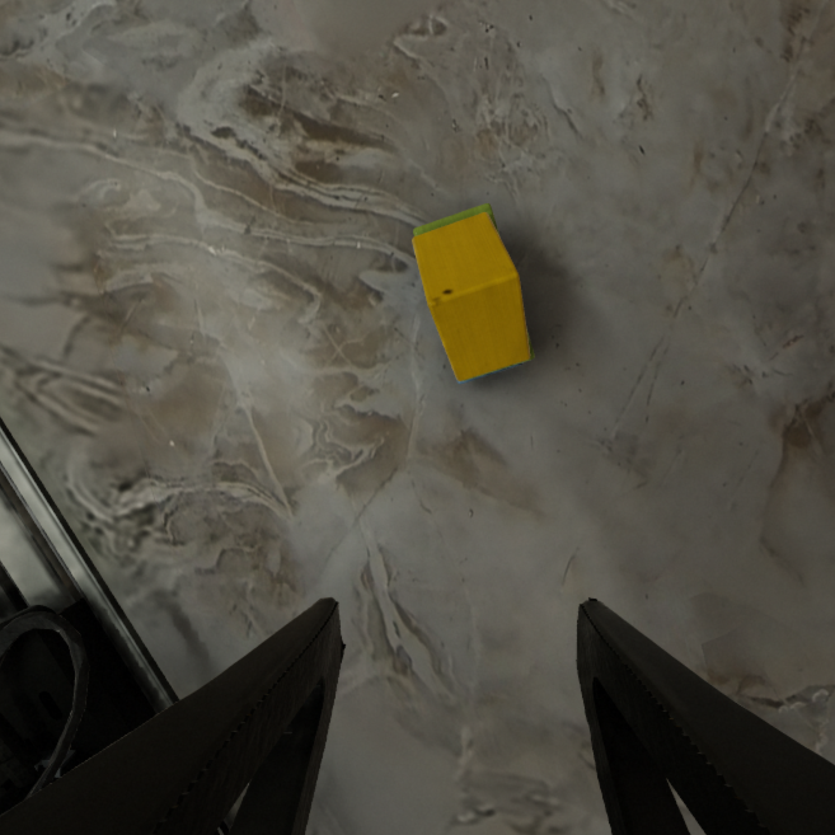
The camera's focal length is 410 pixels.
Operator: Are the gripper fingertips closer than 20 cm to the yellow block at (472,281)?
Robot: yes
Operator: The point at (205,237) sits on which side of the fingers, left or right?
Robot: left
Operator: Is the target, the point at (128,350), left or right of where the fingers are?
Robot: left
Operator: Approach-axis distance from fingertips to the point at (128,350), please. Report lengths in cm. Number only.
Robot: 11.9
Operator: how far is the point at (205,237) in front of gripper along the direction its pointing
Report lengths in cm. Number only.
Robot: 12.3
